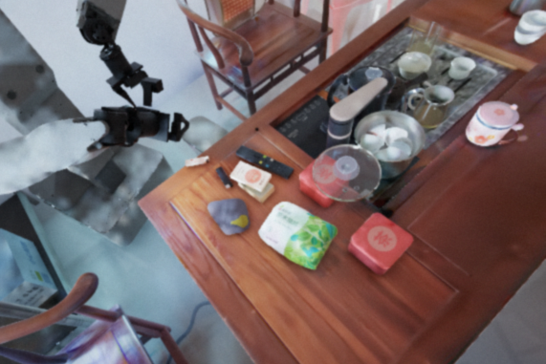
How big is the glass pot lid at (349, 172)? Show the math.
Physical span ≈ 15.5 cm
Edge pixels: (312, 172), (381, 172)
Span in the image = 381 − 312 = 69 px
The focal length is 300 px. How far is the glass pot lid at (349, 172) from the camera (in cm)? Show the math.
Depth = focal length × physical span / span in the image = 300 × 15.5 / 69 = 67.4 cm
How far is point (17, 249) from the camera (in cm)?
137.9
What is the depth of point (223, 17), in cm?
154.4
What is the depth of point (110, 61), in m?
0.808
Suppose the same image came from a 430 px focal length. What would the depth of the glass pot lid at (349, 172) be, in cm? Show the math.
Depth = focal length × physical span / span in the image = 430 × 15.5 / 69 = 96.6 cm
